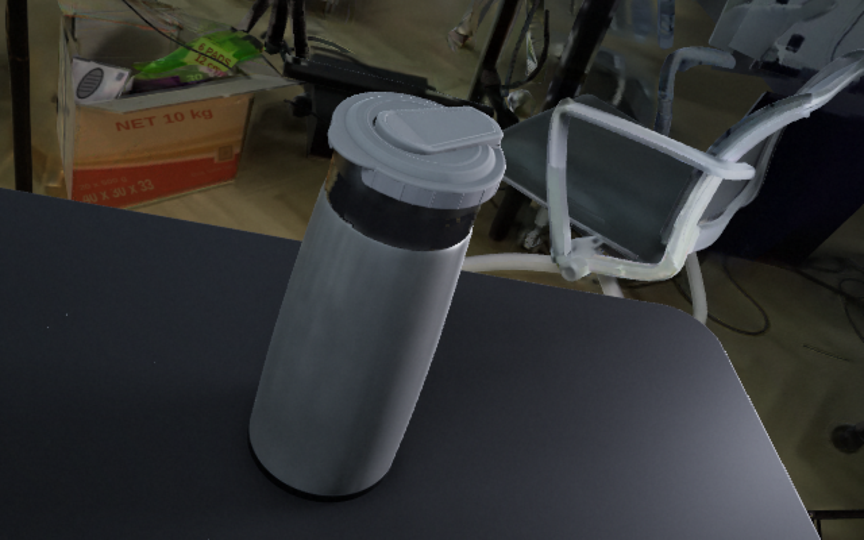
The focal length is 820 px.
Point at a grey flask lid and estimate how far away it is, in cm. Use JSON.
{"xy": [435, 168], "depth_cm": 36.8}
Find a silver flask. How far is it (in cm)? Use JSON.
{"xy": [348, 443], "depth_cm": 46.2}
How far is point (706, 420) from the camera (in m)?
0.661
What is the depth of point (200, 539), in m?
0.455
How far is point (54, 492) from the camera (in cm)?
45.2
